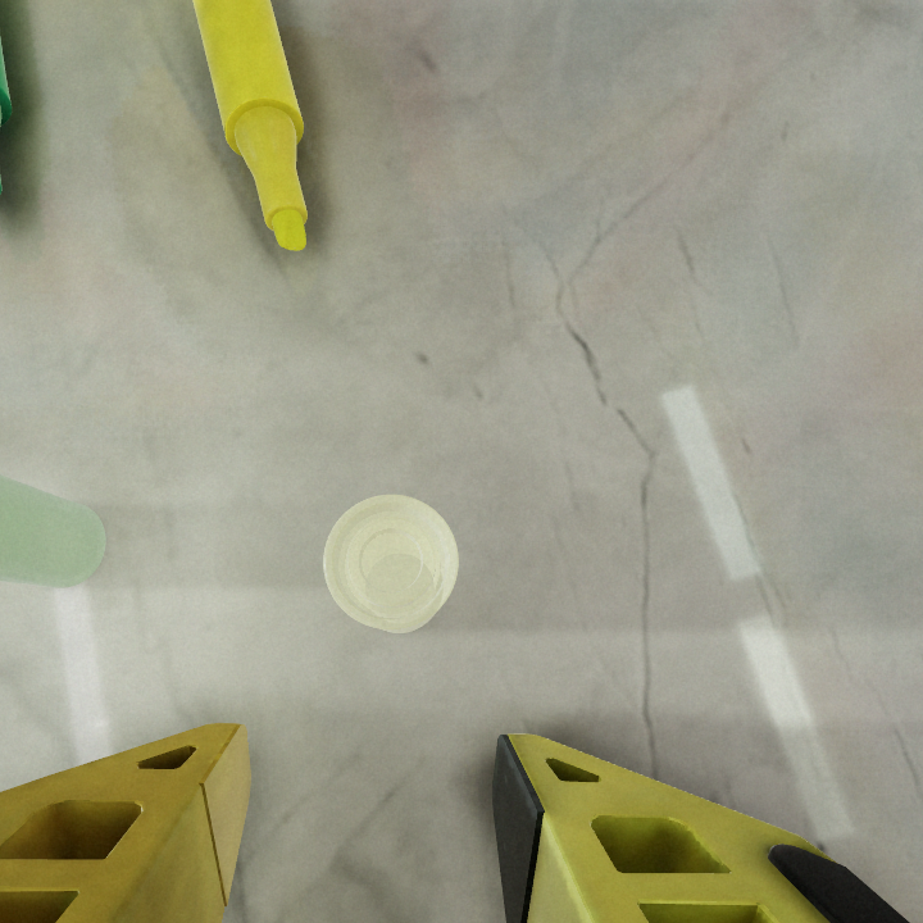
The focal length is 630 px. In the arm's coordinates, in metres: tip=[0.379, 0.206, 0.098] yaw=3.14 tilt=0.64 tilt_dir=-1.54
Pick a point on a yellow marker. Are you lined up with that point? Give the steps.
Yellow marker: at (273, 107)
Going straight down, the gripper lands at: (380, 740)
Offset right in the picture ~ -0.022 m
Offset up in the picture ~ 0.110 m
Picture right, in the arm's axes = (cos(yaw), sin(yaw)) = (cos(3.14), sin(3.14)) = (-1.000, 0.002)
Picture up, in the arm's axes = (-sin(yaw), cos(yaw)) = (-0.002, -1.000)
Move = offset right * picture right + offset up * picture up = -0.022 * (-1.000, 0.002) + 0.110 * (-0.002, -1.000) = (0.022, -0.110) m
New position = tip + move = (0.379, 0.206) + (0.022, -0.110) = (0.401, 0.096) m
Distance to move = sqrt(0.022**2 + (-0.110)**2) = 0.112 m
Lined up (within 0.02 m)? 0.112 >= 0.02, so no
